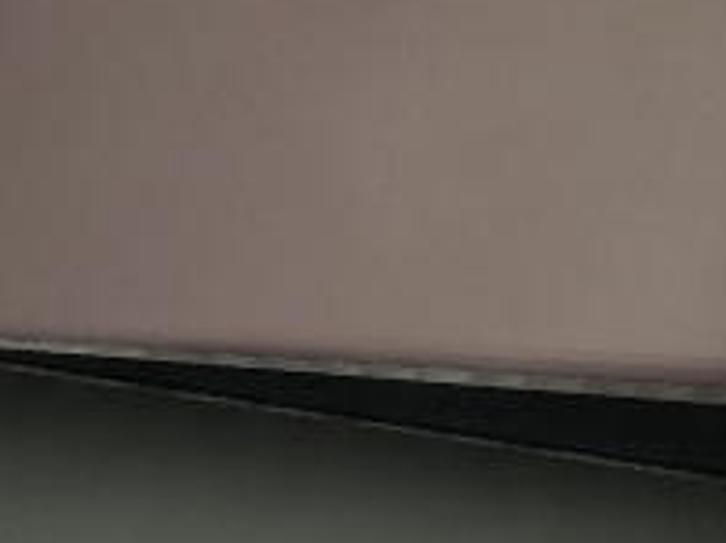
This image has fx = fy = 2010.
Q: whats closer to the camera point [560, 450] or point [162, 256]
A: Point [162, 256].
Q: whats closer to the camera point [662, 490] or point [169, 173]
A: Point [169, 173].
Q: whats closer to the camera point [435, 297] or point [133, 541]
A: Point [435, 297].
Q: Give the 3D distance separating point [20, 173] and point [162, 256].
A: Approx. 1.3 inches.
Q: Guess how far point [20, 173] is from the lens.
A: Approx. 12.7 inches.
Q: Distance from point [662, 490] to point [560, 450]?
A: Approx. 0.8 inches.
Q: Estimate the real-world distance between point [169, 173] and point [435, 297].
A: Approx. 2.0 inches.
